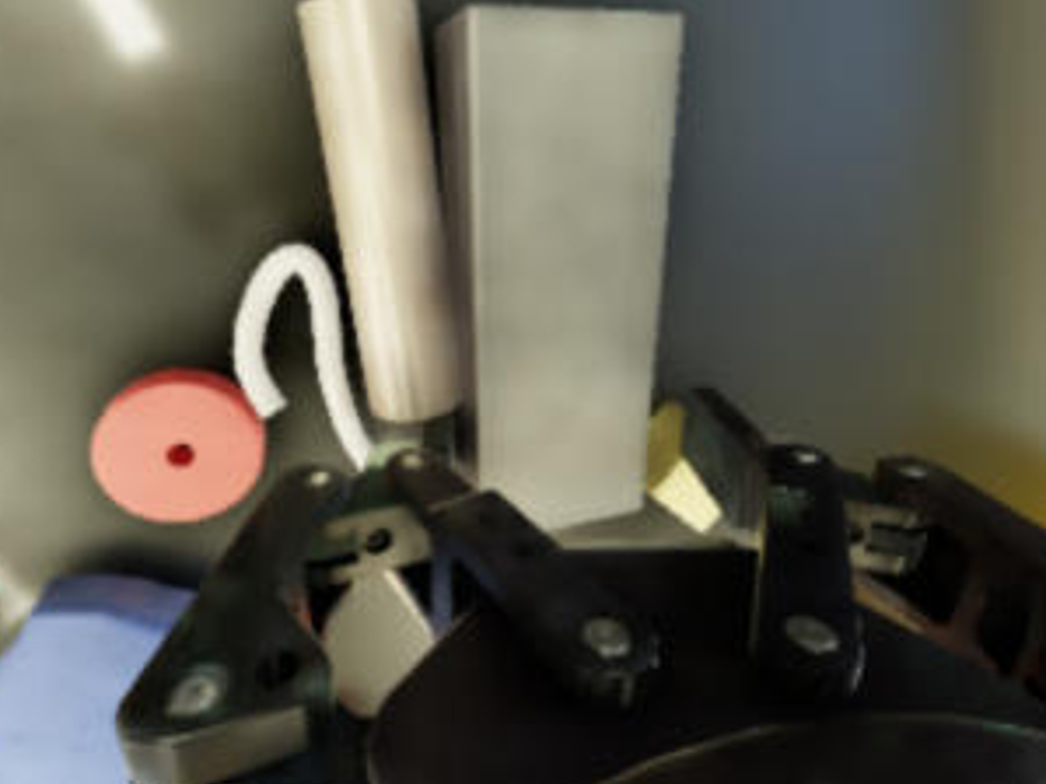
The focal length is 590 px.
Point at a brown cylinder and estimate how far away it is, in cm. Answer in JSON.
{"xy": [372, 78], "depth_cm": 11.5}
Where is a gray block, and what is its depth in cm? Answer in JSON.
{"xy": [592, 169], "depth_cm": 13.2}
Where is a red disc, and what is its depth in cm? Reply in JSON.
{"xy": [138, 442], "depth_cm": 13.6}
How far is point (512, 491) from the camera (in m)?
0.153
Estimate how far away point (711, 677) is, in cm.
7.5
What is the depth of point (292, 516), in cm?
10.2
